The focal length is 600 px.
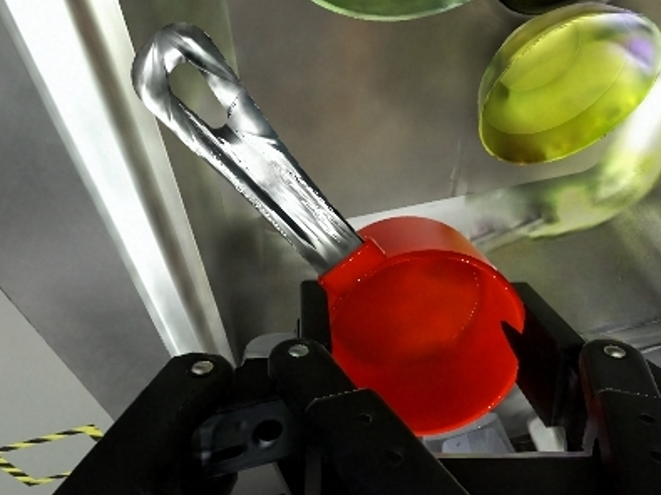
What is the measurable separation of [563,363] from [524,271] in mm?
385

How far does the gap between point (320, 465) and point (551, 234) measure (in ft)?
1.542

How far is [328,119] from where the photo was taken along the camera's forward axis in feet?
1.314

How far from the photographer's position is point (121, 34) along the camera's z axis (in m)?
0.177

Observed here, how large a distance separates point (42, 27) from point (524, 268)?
16.57 inches

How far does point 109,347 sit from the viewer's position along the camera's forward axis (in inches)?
12.45

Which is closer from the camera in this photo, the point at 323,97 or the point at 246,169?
the point at 246,169

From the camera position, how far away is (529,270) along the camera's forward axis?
0.500m

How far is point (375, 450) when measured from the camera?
8.4 centimetres

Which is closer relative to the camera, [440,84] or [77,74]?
[77,74]

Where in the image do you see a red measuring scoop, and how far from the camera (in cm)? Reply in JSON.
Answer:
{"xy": [425, 343], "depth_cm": 18.6}

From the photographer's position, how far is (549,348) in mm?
135

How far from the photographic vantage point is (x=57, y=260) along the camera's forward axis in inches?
9.91

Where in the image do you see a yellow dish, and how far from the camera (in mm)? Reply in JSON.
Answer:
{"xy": [559, 87], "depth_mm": 418}

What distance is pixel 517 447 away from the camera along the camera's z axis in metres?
0.641

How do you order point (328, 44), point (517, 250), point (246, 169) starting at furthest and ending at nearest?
point (517, 250)
point (328, 44)
point (246, 169)

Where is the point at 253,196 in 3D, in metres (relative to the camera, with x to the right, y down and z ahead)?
(-0.018, -0.012, 0.136)

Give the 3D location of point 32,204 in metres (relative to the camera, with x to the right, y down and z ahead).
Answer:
(-0.114, -0.016, 0.224)

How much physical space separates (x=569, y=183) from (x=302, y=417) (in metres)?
0.476
